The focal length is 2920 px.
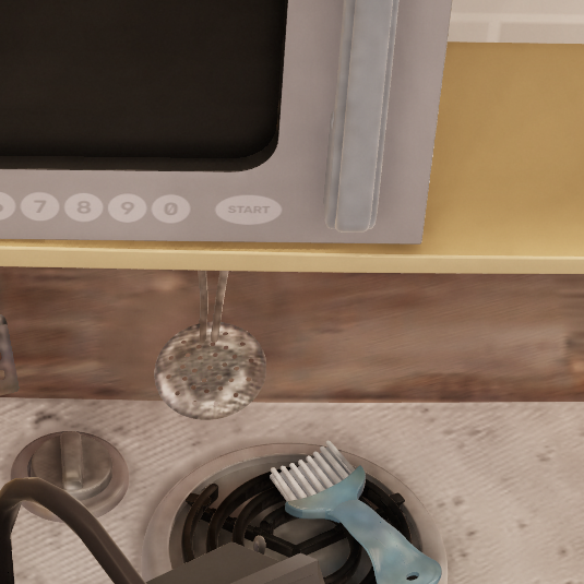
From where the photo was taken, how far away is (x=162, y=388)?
4.197 feet

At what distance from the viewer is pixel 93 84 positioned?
1.050 m

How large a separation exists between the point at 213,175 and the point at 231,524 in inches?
10.76

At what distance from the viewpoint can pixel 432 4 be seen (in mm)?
1022

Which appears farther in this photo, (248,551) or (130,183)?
(130,183)

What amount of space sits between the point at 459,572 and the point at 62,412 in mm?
203

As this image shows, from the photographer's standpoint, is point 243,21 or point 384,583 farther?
point 384,583

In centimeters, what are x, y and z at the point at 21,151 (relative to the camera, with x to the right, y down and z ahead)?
(-9.9, -5.2, 107.0)

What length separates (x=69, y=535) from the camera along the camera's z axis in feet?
4.296

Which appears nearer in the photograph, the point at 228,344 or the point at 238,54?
the point at 238,54

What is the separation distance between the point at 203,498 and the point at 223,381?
0.057 metres

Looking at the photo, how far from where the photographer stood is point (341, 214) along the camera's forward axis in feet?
3.452

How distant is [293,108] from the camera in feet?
3.453

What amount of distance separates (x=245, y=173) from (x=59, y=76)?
7.9 centimetres

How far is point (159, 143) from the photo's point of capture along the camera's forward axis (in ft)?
3.512

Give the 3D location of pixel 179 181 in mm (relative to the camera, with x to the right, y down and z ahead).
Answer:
(-41, -41, 1075)

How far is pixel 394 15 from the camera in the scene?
997 millimetres
